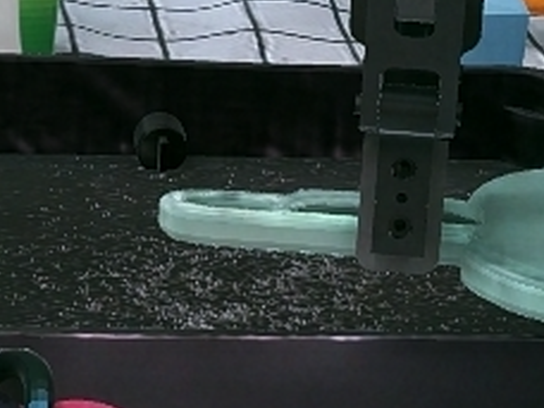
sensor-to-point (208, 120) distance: 1.35 m
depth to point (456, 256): 1.01 m
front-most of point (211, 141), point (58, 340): point (58, 340)
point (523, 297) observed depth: 0.97 m
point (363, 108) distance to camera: 0.96 m
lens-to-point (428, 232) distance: 1.00 m
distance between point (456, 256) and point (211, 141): 0.35 m
